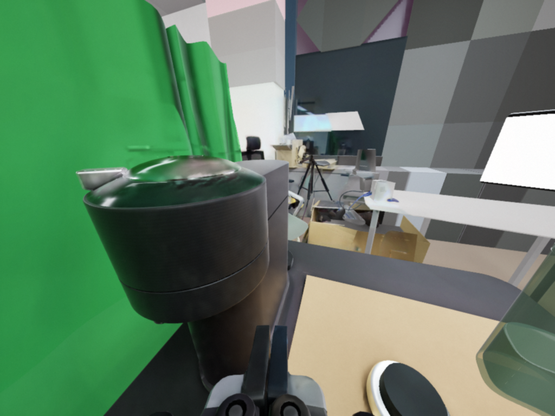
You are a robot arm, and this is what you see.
**how far is it the spot at x=111, y=157 to the spot at x=222, y=314
(A) 11.4 cm (B) 18.6 cm (C) 30.4 cm (D) 7.0 cm**
(C) 30.4 cm

**is the spot at x=15, y=283 nearer to camera compared to the black coffee machine at x=232, y=224
(A) Yes (B) No**
(B) No

**Camera-to-spot at x=240, y=191 range?
(A) 11.7 cm (B) 18.4 cm**
(A) 11.7 cm

**What's the distance between the spot at x=240, y=191 and the black coffee machine at x=232, y=224 in centimeters?**
2.4 cm.

**Can you tell me whether the spot at x=111, y=157 or the spot at x=248, y=230 is closer to the camera?
(A) the spot at x=111, y=157 (B) the spot at x=248, y=230**
(B) the spot at x=248, y=230

**Distance of the spot at x=498, y=283 from the lens?
(A) 85.2 cm (B) 40.7 cm**
(B) 40.7 cm

**Is the spot at x=376, y=335 nearer to the camera than the spot at x=222, y=314, or the other way round?
(A) the spot at x=222, y=314 (B) the spot at x=376, y=335**
(A) the spot at x=222, y=314

